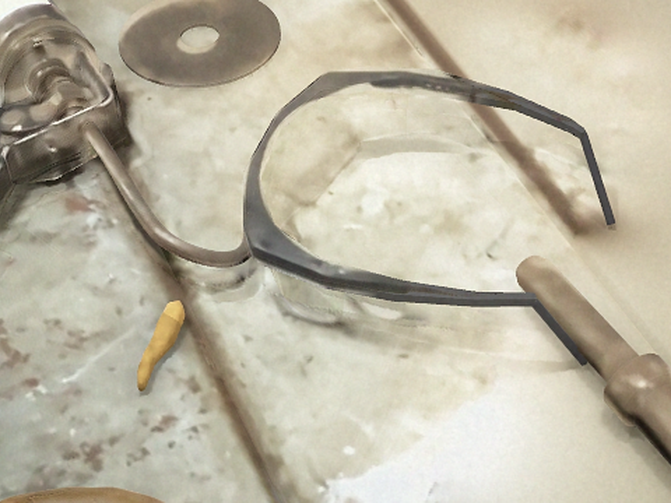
(1) Can you measure the clear safety glasses at <277, 166> to the grinding disc at <157, 56>? Round it.
Solution: 15 cm
(2) Tell me the distance from the viewpoint to the grinding disc at <157, 56>. Round it.
Solution: 83 cm
(3) distance camera the clear safety glasses at <277, 166>
Round it.
Solution: 71 cm
(4) Estimate the distance from the camera to the caulking gun at <34, 84>. Round it.
Solution: 76 cm
(5) need distance the caulking gun at <34, 84> to the point at <308, 91>
Round it.
Solution: 14 cm
(6) How far does the point at <193, 70> lie from the point of view of this shot? Round it.
Solution: 82 cm
(7) Camera-to-point at <385, 289> range? Round it.
Solution: 63 cm
